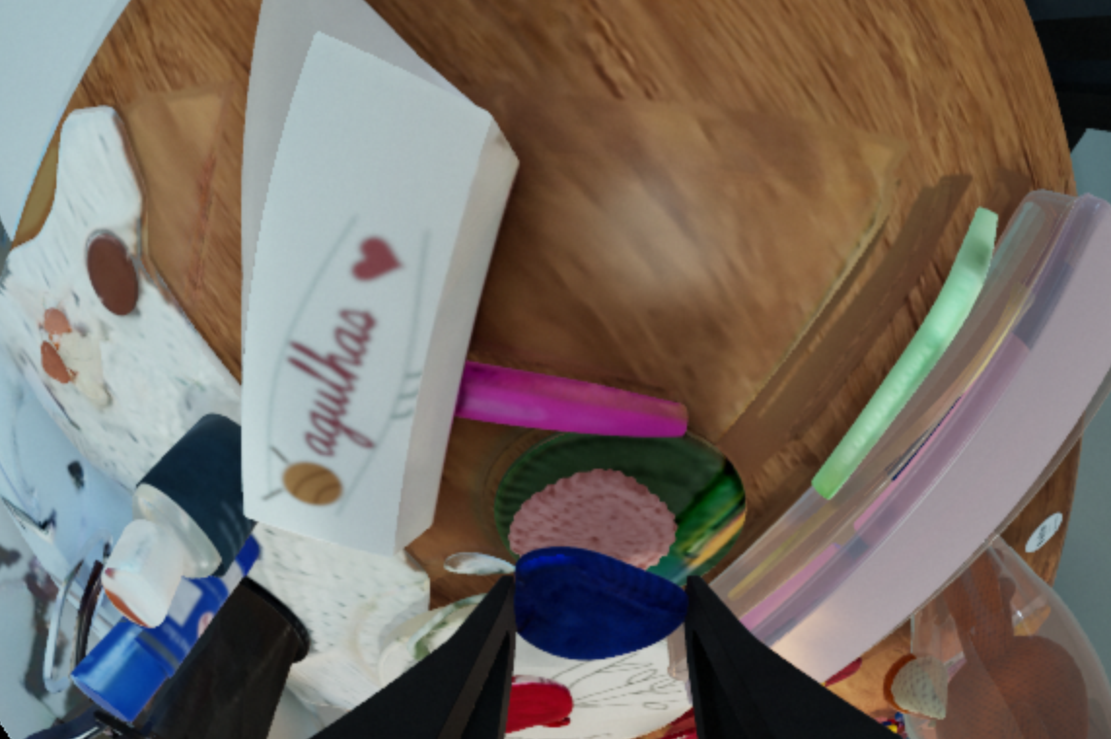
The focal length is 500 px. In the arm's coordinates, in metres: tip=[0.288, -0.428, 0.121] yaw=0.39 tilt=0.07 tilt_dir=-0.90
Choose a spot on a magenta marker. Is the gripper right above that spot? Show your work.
Magenta marker: pixel (547, 403)
Where the gripper would land: (598, 531)
Offset right in the picture ≈ -0.012 m
Offset up in the picture ≈ 0.047 m
Picture right, in the arm's axes = (cos(yaw), sin(yaw)) = (cos(0.39), sin(0.39)) = (0.925, 0.380)
Picture up, in the arm's axes = (-sin(yaw), cos(yaw)) = (-0.380, 0.925)
Move = offset right * picture right + offset up * picture up = -0.012 * (0.925, 0.380) + 0.047 * (-0.380, 0.925) = (-0.029, 0.039) m
Target = tip + move = (0.288, -0.428) + (-0.029, 0.039) = (0.259, -0.389) m
Length of the move = sqrt((-0.029)^2 + 0.039^2) = 0.049 m
Lined up (within 0.02 m)? 0.049 >= 0.02, so no
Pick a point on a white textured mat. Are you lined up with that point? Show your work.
White textured mat: pixel (141, 374)
Where the gripper would land: (598, 531)
Offset right in the picture ≈ -0.164 m
Offset up in the picture ≈ 0.047 m
Picture right, in the arm's axes = (cos(yaw), sin(yaw)) = (cos(0.39), sin(0.39)) = (0.925, 0.380)
Picture up, in the arm's axes = (-sin(yaw), cos(yaw)) = (-0.380, 0.925)
Move = offset right * picture right + offset up * picture up = -0.164 * (0.925, 0.380) + 0.047 * (-0.380, 0.925) = (-0.170, -0.019) m
Target = tip + move = (0.288, -0.428) + (-0.170, -0.019) = (0.118, -0.447) m
Length of the move = sqrt((-0.170)^2 + (-0.019)^2) = 0.171 m
Lined up (within 0.02 m)? 0.171 >= 0.02, so no
